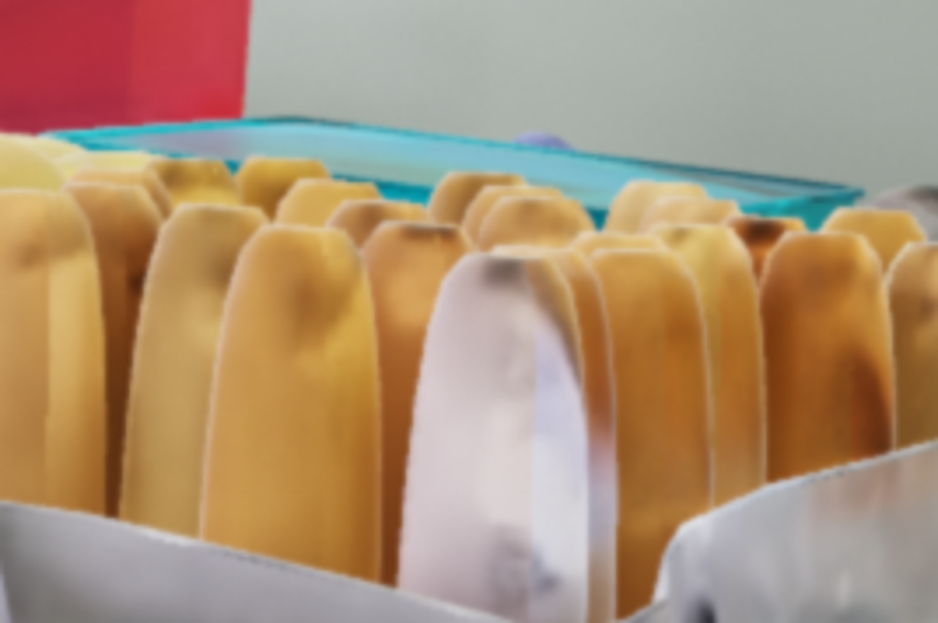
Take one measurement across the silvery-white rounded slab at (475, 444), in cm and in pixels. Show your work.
Real size ≈ 5.2 cm
Endpoints: (409, 444), (588, 444)
Apparent size = 588 − 409 = 179 px
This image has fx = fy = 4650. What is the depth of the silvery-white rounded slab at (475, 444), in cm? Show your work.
Distance = focal length × real size ÷ apparent size = 4650 × 5.2 ÷ 179 = 135.1 cm
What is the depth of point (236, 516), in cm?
139.5
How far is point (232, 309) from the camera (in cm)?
140.4
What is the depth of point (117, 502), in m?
1.483
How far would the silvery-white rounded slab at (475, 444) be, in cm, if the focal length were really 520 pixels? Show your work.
Distance = focal length × real size ÷ apparent size = 520 × 5.2 ÷ 179 = 15.1 cm
